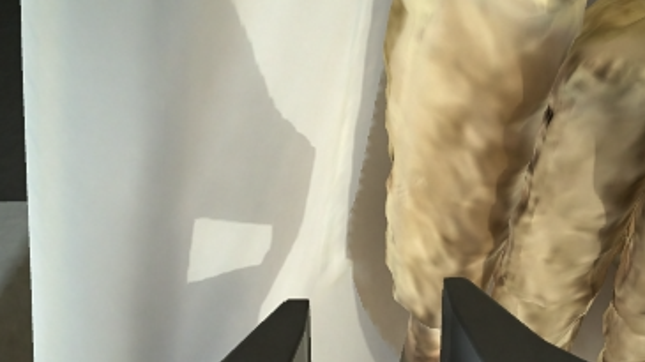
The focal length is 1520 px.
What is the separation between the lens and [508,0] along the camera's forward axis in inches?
6.93

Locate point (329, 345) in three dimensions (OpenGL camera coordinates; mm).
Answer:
(1, -25, -229)

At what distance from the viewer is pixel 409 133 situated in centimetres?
20.0

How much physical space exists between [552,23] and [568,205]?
0.024 meters

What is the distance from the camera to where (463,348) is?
150 millimetres

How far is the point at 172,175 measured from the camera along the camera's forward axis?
0.134 meters

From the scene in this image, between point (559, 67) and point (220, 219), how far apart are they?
2.00 inches

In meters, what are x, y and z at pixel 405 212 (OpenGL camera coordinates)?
(0.011, -0.004, -0.209)

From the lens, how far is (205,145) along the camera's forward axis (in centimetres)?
13.9

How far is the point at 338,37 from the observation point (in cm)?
17.8

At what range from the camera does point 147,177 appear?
0.433 feet

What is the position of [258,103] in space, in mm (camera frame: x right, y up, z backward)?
(-6, 8, -153)

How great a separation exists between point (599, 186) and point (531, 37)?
0.021 metres

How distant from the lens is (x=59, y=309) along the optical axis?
14.6cm

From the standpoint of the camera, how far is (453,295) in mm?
165
